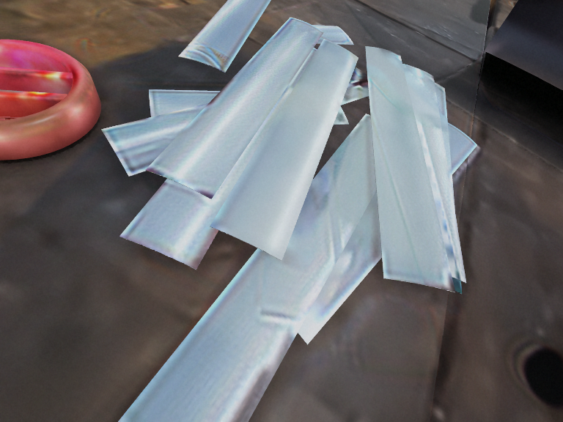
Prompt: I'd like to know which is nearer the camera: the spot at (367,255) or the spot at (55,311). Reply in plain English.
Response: It looks like the spot at (55,311) is nearer.

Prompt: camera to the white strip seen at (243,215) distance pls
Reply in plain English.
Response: 8.4 cm or so.

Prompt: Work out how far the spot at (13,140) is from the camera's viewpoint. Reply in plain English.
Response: 7.8 cm.

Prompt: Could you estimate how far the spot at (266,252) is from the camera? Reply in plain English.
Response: 8.1 cm or so.

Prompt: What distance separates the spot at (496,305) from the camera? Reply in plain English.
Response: The depth is 9.6 cm.

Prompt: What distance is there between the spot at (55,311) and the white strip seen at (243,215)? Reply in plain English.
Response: 5.2 cm

